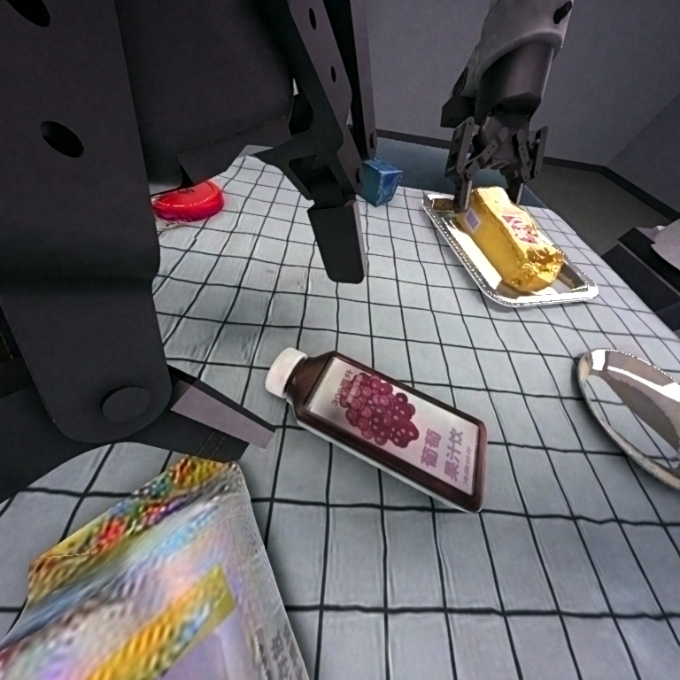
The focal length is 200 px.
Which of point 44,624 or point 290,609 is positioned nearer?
point 44,624

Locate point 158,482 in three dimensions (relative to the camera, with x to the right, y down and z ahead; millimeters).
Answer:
(-107, 84, 119)

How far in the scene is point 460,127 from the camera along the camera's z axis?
27.1 cm

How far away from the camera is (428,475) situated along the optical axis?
0.391 feet

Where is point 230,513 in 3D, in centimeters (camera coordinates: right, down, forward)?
(-5.8, 9.1, 10.7)

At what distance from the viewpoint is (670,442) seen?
0.187m

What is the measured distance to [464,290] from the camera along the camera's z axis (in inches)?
10.31

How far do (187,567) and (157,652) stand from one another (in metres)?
0.022

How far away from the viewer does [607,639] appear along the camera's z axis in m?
0.120

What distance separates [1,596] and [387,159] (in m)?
0.702

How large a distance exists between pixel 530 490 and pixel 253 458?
211mm

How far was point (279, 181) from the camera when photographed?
34.5cm

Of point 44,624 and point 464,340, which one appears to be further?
point 464,340

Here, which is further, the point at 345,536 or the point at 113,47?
the point at 345,536

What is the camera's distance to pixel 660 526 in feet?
0.503

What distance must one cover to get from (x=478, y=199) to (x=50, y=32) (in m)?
0.406

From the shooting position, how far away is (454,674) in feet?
0.352
